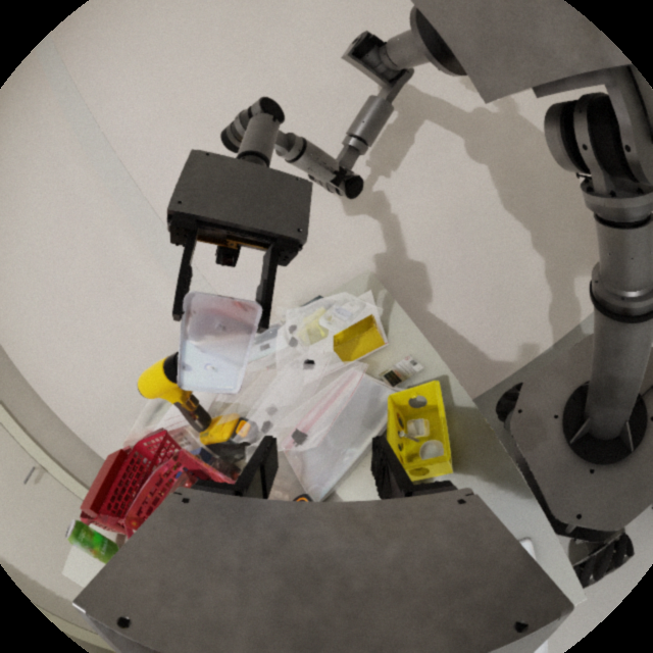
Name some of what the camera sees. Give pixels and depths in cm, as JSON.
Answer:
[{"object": "clear plastic bag", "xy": [303, 375], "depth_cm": 45.1}, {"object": "green can", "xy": [102, 544], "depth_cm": 32.2}, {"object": "red container", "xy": [107, 479], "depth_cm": 43.6}, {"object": "red basket", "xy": [131, 518], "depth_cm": 30.2}]

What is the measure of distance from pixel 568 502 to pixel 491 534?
2.021ft

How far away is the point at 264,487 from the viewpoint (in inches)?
6.00

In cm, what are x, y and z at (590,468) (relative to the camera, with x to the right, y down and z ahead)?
(59.2, 31.9, 36.2)

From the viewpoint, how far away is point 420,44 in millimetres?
260

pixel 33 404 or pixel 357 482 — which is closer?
pixel 357 482

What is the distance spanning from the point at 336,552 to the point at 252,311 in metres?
0.200

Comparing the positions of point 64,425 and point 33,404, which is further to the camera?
point 64,425

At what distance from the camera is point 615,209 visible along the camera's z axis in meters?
0.179

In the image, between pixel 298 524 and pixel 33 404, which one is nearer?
pixel 298 524

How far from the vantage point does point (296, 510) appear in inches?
3.87

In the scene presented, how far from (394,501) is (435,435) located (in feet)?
0.635

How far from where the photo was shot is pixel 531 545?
124 millimetres

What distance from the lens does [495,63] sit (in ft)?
0.610

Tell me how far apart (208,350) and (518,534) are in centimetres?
32.0

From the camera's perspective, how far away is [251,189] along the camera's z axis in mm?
251

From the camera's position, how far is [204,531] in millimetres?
78

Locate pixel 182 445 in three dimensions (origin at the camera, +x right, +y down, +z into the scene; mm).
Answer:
(-332, 273, 541)
